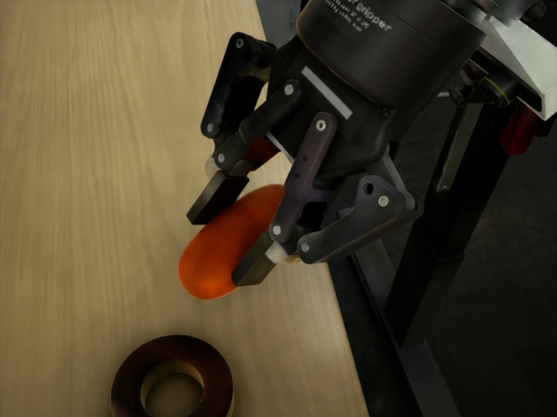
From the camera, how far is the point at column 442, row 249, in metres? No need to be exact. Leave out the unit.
0.90
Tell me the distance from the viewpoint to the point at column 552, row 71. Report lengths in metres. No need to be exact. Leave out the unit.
0.30
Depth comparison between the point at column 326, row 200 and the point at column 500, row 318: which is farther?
point at column 500, row 318
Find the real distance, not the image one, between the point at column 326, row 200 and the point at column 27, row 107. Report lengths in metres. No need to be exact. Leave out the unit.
0.30
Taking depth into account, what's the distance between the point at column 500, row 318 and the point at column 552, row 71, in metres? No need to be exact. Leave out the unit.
1.04
